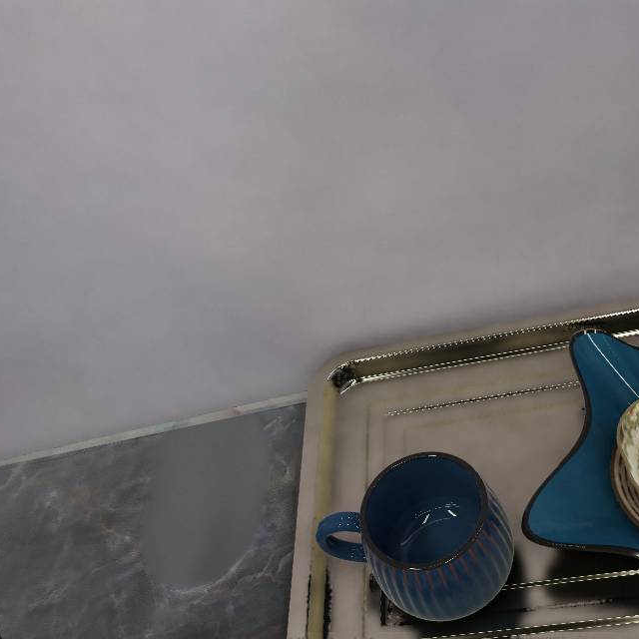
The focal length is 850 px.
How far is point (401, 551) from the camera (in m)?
0.510
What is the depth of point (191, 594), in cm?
54.2
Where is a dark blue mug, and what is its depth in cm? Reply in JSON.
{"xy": [413, 545], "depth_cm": 51.2}
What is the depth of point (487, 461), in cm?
54.4
